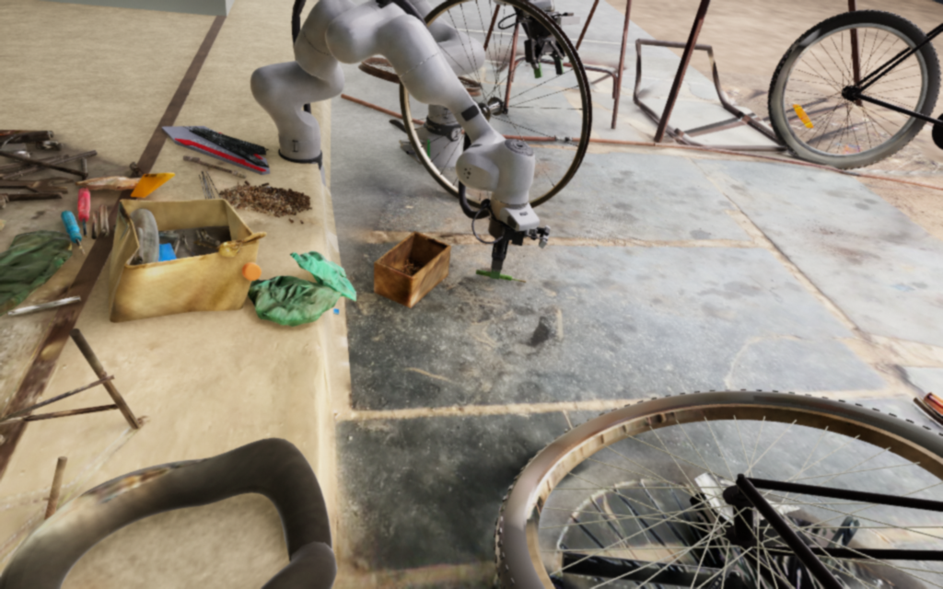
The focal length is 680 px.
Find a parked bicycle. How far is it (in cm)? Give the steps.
Pixel: (915, 34)
Opposite edges: (855, 10), (855, 168)
Size in pixels = 168 − 10 = 158 px
True size ≈ 59.7 cm
Distance from the camera = focal length × true size ÷ size in pixels = 680 × 59.7 ÷ 158 = 256.9 cm
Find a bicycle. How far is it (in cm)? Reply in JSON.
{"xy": [518, 533], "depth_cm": 100.9}
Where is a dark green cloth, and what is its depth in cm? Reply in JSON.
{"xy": [17, 267], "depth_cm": 125.4}
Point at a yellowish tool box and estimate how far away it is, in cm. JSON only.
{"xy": [184, 292], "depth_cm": 123.3}
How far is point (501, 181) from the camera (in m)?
1.53
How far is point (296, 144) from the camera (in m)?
1.81
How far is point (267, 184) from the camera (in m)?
1.70
